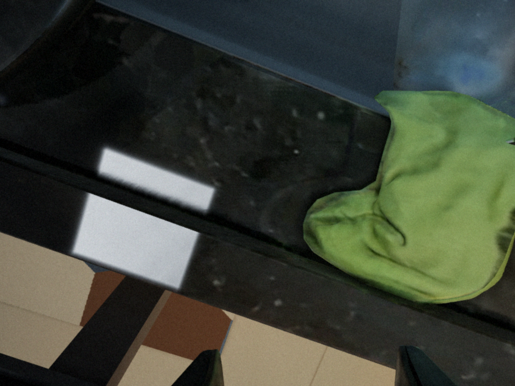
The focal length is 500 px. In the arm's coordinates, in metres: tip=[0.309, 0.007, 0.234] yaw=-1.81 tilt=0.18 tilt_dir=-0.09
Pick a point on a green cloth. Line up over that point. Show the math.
Green cloth: pixel (459, 159)
Going straight down, the gripper lands at: (308, 154)
Gap right in the image ≈ 0.091 m
Gap up in the image ≈ -0.003 m
Image right, in the arm's axes = (cos(yaw), sin(yaw)) = (cos(-1.81), sin(-1.81)) = (-0.237, -0.972)
Image up, in the arm's axes = (-sin(yaw), cos(yaw)) = (0.972, -0.237)
Move = gap right × image right + gap up × image up = 0.091 × (-0.237, -0.972) + (-0.003) × (0.972, -0.237) = (-0.024, -0.088) m
Target = tip + move = (0.309, 0.007) + (-0.024, -0.088) = (0.285, -0.081) m
Distance to move = √((-0.024)² + (-0.088)²) = 0.091 m
Lined up before moving (within 0.02 m)? 0.091 ≥ 0.02, so no
